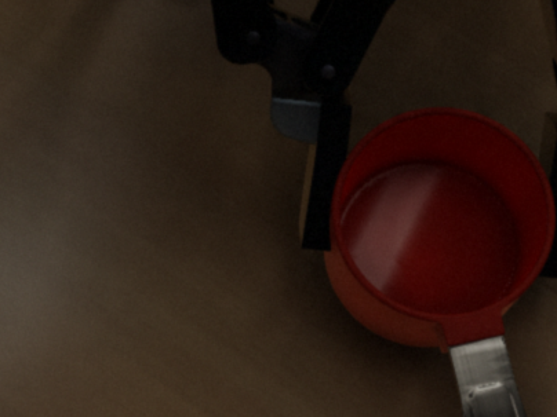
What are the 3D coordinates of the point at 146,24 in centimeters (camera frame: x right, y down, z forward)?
(-3.6, -5.0, 59.5)

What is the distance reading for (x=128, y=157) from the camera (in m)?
0.572

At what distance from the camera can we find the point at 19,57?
590mm

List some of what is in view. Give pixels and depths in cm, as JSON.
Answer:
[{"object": "small red measuring cup", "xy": [443, 194], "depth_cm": 55.0}]

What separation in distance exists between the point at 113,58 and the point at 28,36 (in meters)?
0.025

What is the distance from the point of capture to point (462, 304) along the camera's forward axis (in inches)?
21.35

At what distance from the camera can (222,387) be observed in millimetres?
535

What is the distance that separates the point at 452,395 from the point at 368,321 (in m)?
0.028

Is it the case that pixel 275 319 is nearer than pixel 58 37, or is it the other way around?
pixel 275 319

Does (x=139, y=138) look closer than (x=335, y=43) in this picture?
No

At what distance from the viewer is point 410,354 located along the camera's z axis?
540 mm

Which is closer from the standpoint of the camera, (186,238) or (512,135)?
(512,135)

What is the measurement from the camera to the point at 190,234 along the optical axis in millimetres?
559

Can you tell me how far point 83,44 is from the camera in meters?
0.592

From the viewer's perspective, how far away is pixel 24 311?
0.547 metres

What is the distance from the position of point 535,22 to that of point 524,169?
0.267 ft

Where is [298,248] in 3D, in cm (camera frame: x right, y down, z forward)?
(0.5, 1.0, 55.7)

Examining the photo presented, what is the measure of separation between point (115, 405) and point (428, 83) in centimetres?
12.5
